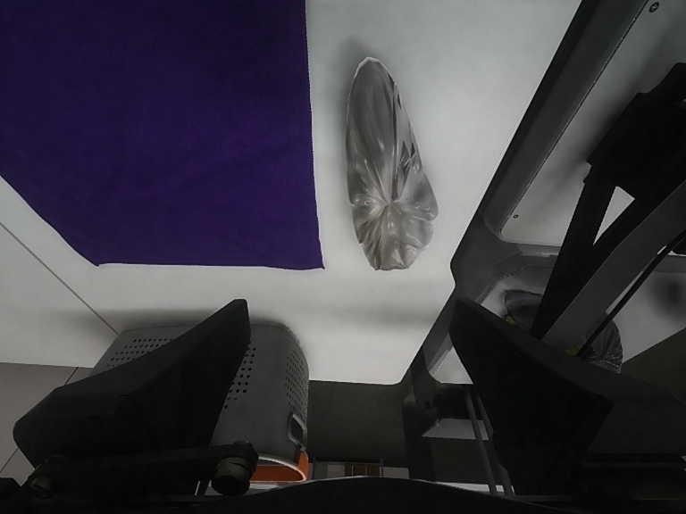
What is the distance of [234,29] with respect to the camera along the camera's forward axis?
19.2 cm

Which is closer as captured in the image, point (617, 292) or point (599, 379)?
point (599, 379)

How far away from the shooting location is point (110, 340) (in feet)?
1.804

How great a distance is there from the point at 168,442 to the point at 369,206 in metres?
0.206

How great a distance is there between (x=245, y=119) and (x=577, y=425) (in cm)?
27.4

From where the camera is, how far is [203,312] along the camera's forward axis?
18.23 inches

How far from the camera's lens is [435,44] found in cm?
19.5

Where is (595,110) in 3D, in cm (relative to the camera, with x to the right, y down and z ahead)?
(36.1, -21.0, 38.2)

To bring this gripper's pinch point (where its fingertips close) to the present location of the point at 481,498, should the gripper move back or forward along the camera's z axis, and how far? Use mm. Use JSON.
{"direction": "back", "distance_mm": 90}

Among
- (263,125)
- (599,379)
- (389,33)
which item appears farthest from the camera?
(263,125)

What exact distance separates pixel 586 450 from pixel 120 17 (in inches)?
12.98

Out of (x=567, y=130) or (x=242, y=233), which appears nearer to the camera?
(x=242, y=233)

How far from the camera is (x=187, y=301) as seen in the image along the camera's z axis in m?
0.440

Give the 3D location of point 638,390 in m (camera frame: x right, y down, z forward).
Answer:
(0.068, 0.031, 0.061)

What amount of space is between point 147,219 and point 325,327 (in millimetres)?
311

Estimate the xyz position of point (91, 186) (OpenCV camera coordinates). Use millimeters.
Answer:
(-272, -76, 289)

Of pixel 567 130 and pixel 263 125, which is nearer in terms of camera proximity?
pixel 263 125

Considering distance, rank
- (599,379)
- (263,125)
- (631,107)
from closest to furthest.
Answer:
(599,379)
(263,125)
(631,107)

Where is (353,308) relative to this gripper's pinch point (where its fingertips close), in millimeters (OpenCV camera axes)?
(13, 54, 307)

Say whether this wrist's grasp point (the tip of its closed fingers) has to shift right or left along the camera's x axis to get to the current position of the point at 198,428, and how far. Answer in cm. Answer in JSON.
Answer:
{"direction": "left", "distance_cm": 5.1}

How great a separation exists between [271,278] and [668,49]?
59.0 centimetres

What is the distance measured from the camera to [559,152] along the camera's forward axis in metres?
0.426

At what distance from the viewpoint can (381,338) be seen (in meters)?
0.505

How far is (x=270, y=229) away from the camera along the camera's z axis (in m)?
0.322

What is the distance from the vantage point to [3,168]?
27.5 centimetres

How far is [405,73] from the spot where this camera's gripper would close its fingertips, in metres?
0.196

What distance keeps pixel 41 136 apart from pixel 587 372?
0.419 m
